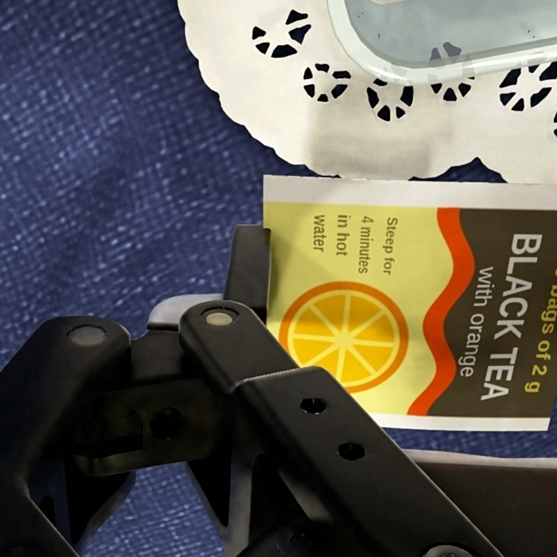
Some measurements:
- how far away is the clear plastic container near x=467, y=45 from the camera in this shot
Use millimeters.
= 170
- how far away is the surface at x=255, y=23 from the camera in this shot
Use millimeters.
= 210
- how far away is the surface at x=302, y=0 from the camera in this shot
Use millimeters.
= 207
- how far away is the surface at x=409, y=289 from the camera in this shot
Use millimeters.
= 166
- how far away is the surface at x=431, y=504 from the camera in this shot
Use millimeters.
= 83
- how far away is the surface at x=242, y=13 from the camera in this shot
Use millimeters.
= 209
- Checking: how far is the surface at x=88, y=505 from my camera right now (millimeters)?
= 119
